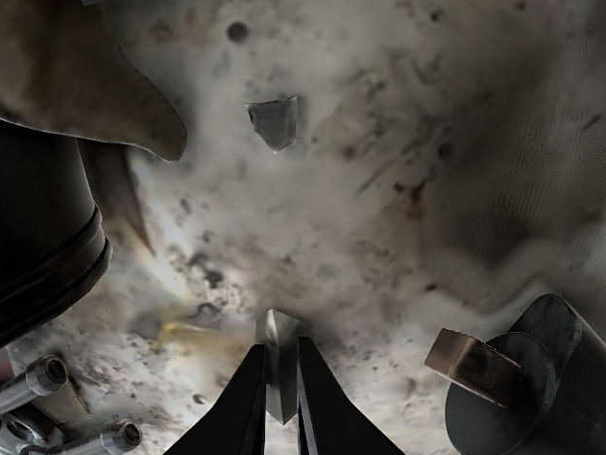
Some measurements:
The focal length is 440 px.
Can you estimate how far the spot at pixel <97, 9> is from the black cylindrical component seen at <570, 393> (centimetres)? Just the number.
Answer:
12.6
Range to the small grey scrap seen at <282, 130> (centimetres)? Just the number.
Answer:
8.4
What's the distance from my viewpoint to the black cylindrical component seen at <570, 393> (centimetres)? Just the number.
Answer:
8.8
